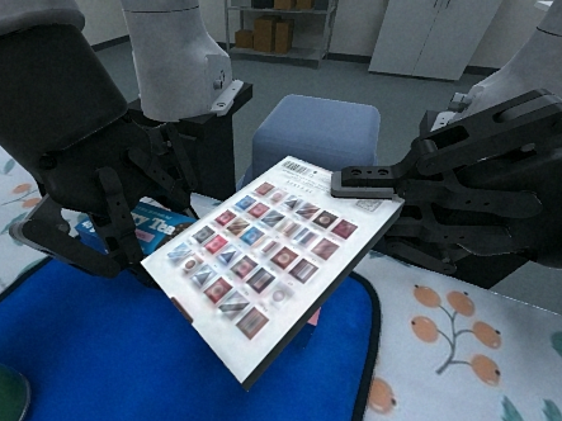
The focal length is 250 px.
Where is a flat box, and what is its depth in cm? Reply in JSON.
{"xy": [268, 279], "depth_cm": 13.7}
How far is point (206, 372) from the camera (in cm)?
18.3
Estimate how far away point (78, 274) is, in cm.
24.1
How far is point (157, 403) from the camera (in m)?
0.171
